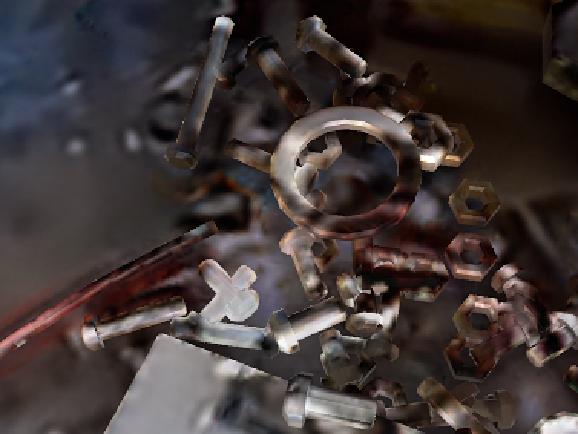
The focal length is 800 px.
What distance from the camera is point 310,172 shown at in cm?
12.6

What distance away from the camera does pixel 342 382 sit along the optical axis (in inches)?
4.36

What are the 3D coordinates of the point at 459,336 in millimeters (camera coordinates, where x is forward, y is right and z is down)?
(114, 25, 17)

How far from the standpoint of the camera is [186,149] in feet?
0.42

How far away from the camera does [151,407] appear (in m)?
0.10

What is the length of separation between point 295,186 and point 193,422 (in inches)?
1.47

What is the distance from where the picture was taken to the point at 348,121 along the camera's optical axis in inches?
4.90

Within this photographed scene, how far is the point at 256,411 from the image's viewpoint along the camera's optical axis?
103 millimetres

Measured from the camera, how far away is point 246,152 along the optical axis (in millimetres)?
129

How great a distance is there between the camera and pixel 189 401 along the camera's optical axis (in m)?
0.10

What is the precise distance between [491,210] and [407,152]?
0.02 metres

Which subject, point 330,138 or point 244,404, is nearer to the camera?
point 244,404

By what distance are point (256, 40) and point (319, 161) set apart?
22mm

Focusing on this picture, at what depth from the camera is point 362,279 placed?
0.12m

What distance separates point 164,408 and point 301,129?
46mm

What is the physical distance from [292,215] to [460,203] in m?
0.03

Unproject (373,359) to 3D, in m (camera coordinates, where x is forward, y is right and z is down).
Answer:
(0.114, 0.012, 0.020)

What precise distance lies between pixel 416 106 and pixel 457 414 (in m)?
0.05

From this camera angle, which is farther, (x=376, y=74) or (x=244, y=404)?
(x=376, y=74)

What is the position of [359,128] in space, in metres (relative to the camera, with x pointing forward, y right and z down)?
(0.125, 0.011, -0.014)
